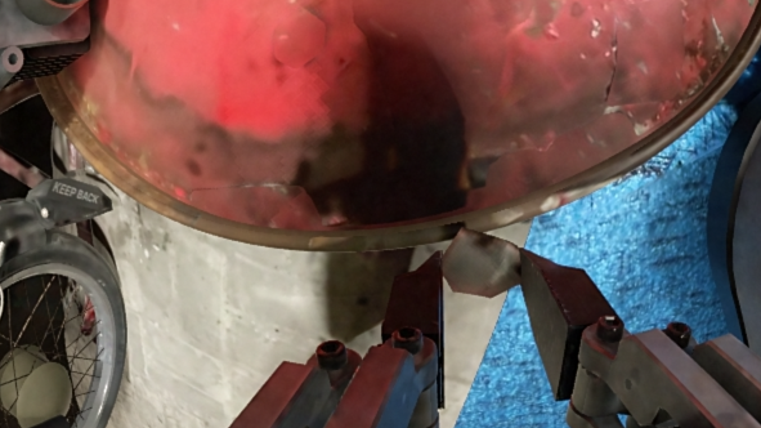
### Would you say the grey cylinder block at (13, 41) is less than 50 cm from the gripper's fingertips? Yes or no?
yes

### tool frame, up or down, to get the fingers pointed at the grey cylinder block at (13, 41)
up

